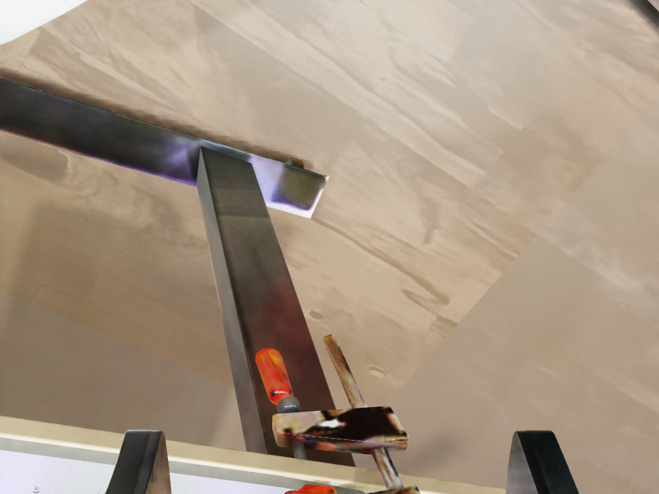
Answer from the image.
the spot at [269, 242] distance from viewpoint:
1.00 m
the spot at [381, 451] distance from viewpoint:
0.60 m
the spot at [66, 400] distance from viewpoint:
1.49 m
